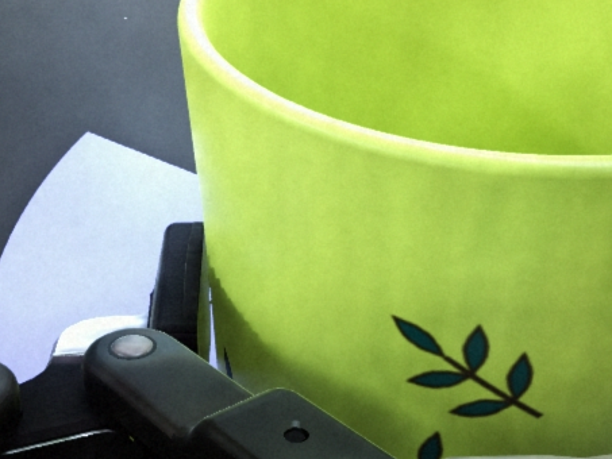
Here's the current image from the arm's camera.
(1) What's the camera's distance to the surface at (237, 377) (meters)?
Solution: roughly 0.147 m
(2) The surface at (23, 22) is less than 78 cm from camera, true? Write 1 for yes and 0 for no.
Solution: 1
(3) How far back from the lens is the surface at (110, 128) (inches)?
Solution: roughly 11.0 in
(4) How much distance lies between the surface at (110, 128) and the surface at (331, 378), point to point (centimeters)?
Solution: roughly 16.7 cm
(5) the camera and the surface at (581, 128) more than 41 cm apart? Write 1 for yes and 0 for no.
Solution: 0
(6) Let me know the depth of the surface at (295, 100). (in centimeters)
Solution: roughly 17.4 cm
